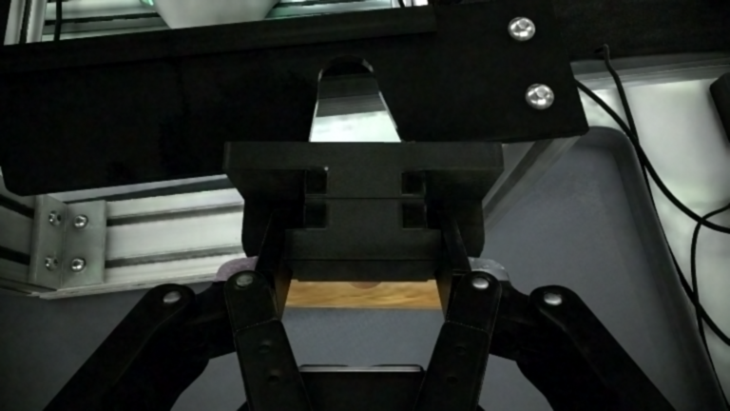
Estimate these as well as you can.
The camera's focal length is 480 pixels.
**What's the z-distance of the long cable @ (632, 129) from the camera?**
51.2 cm.

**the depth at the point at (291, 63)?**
23.9 cm.

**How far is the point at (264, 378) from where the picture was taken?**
10.3 cm.

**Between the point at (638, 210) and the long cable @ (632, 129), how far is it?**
9.1 cm.

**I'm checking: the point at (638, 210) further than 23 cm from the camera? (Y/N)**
Y.

